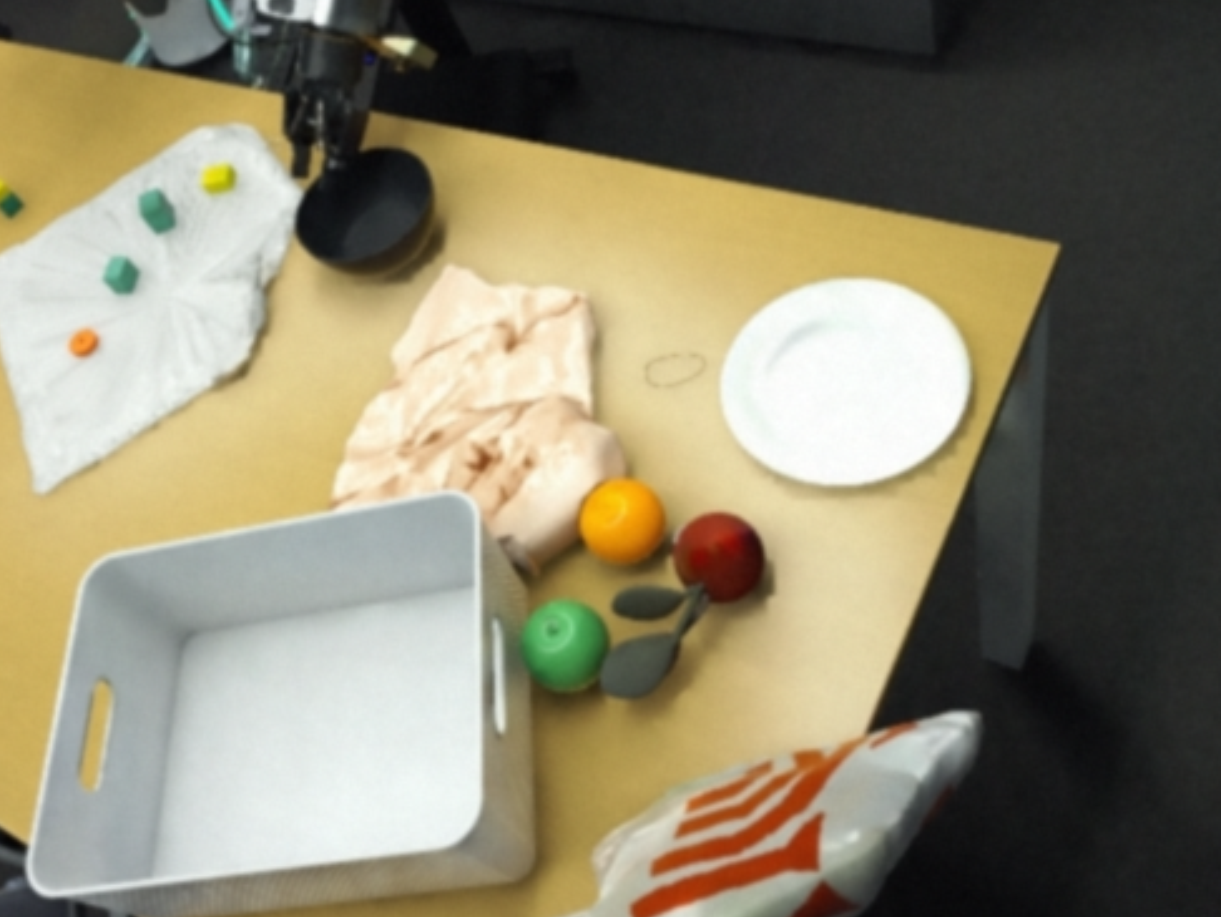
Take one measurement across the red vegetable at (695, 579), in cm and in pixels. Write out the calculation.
True span ≈ 18.0 cm
Edges: (600, 675), (750, 525)
Span in pixels = sqrt((750 - 600)^2 + (675 - 525)^2) = 212 px
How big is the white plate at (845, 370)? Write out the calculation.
True span ≈ 22.7 cm
Edges: (721, 381), (969, 381)
Span in pixels = 969 - 721 = 248 px
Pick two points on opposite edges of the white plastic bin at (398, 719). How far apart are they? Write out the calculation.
True span ≈ 31.6 cm
Edges: (253, 527), (297, 906)
Span in pixels = sqrt((297 - 253)^2 + (906 - 527)^2) = 382 px
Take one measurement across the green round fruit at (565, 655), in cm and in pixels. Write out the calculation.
True span ≈ 7.5 cm
Edges: (565, 600), (565, 690)
Span in pixels = 690 - 600 = 90 px
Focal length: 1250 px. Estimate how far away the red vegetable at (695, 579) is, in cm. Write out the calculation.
Distance from the camera = focal length * true span / span in pixels = 1250 * 18.0 / 212 = 106.1 cm
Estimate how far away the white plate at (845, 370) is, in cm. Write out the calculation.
Distance from the camera = focal length * true span / span in pixels = 1250 * 22.7 / 248 = 114.4 cm
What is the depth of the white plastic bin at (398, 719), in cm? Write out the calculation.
Distance from the camera = focal length * true span / span in pixels = 1250 * 31.6 / 382 = 103.4 cm
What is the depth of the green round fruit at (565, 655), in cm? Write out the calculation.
Distance from the camera = focal length * true span / span in pixels = 1250 * 7.5 / 90 = 104.2 cm
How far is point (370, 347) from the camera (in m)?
1.393
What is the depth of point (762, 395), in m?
1.202
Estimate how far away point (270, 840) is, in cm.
110.6
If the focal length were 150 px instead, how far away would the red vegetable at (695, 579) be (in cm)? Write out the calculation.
Distance from the camera = focal length * true span / span in pixels = 150 * 18.0 / 212 = 12.7 cm
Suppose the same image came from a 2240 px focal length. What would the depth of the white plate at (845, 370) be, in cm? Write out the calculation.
Distance from the camera = focal length * true span / span in pixels = 2240 * 22.7 / 248 = 205.0 cm
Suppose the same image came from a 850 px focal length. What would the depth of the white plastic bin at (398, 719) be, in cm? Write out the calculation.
Distance from the camera = focal length * true span / span in pixels = 850 * 31.6 / 382 = 70.3 cm
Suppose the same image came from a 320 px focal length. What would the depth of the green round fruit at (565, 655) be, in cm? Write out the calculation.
Distance from the camera = focal length * true span / span in pixels = 320 * 7.5 / 90 = 26.7 cm
